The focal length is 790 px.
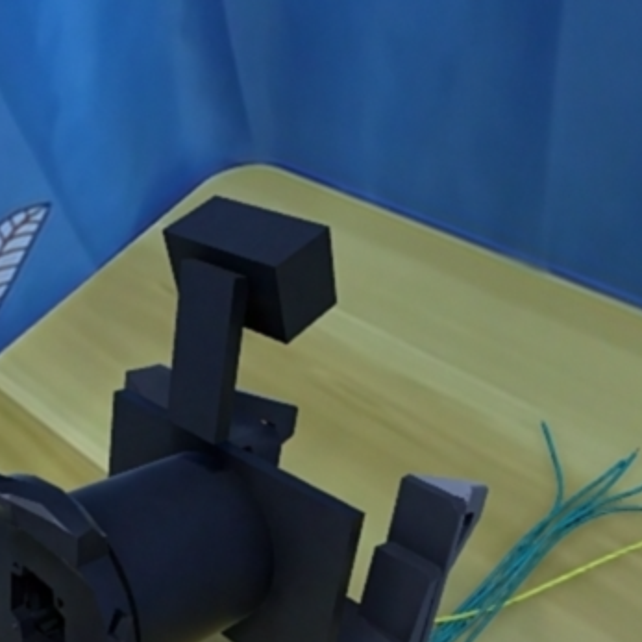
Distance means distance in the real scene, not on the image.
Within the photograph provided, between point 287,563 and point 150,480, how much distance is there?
1.88 inches

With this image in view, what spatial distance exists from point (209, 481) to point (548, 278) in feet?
1.063

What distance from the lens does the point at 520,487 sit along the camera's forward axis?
399 mm

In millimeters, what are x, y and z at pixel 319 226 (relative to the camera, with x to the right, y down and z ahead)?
(-2, -23, 213)

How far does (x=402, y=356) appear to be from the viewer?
0.468 m

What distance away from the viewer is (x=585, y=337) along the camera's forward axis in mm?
460

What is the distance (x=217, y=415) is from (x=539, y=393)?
0.266 metres

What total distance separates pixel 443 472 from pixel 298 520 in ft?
0.661

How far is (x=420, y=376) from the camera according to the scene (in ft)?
1.495

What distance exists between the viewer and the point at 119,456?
0.880ft

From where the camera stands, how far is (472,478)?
1.330 feet

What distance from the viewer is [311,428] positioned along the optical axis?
1.442 ft

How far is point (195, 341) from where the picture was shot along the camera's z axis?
21.6cm

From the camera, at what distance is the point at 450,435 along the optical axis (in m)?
0.425

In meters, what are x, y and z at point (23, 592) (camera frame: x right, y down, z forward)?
(-0.084, 0.076, 0.205)

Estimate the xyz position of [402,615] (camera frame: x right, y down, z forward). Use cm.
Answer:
(2.4, 8.9, 23.1)
